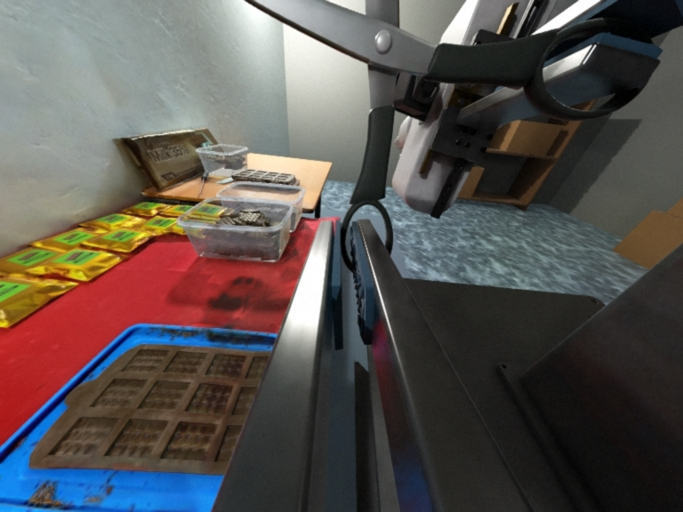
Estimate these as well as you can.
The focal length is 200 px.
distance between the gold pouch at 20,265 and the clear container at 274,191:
469 millimeters
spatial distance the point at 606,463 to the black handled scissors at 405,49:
380 millimeters
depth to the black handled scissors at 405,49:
63 millimeters
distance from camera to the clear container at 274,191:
583 millimeters
